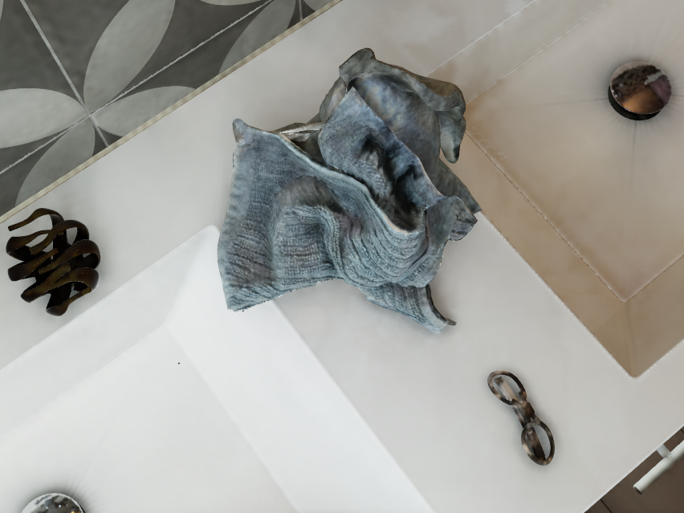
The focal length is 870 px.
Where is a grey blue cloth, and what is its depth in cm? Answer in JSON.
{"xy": [335, 211], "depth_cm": 69.8}
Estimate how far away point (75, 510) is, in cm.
79.2
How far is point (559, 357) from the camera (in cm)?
72.1
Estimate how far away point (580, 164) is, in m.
0.93
